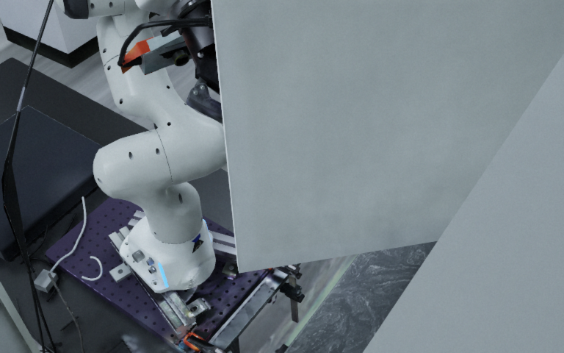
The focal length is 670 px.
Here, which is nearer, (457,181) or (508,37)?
(508,37)

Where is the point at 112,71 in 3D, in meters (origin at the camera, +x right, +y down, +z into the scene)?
(-0.310, -0.192, 1.232)

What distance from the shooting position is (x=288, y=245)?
848 millimetres

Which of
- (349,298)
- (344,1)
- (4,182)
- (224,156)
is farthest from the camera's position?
(349,298)

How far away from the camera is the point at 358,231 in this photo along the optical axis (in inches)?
33.66

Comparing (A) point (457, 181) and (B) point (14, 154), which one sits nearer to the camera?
(A) point (457, 181)

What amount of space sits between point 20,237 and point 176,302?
36.2 cm

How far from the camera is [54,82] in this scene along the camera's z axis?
6.703ft

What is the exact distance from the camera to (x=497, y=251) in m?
0.263

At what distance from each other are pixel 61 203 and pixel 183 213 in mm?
493

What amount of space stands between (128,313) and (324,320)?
1.430 feet

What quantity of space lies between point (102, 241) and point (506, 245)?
1.432m

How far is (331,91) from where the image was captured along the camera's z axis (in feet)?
2.224

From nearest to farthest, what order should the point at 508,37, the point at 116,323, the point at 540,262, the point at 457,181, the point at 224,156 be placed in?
the point at 540,262
the point at 508,37
the point at 457,181
the point at 224,156
the point at 116,323

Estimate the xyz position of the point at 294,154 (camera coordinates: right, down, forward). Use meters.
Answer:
(0.014, -0.024, 0.733)

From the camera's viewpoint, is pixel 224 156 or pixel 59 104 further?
pixel 59 104

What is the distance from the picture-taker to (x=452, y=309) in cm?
24.6

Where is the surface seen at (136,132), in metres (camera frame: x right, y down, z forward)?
(-0.407, -0.123, 1.887)

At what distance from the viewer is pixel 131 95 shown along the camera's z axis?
1217mm

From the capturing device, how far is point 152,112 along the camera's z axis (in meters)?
1.236

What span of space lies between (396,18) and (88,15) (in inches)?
28.78

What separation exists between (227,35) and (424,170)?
311 mm

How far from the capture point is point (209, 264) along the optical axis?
1.466 metres
